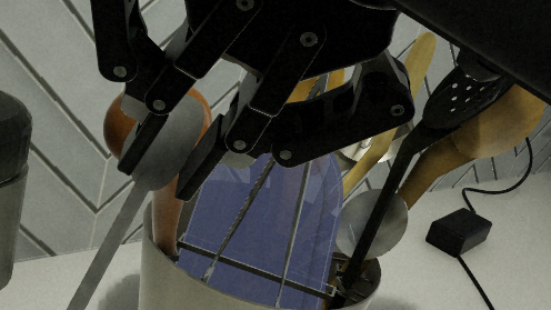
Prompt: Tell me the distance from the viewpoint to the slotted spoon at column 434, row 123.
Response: I'd estimate 560 millimetres.

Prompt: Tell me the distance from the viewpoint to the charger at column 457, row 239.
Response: I'd estimate 986 millimetres.

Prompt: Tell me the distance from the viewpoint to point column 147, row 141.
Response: I'd estimate 288 millimetres.

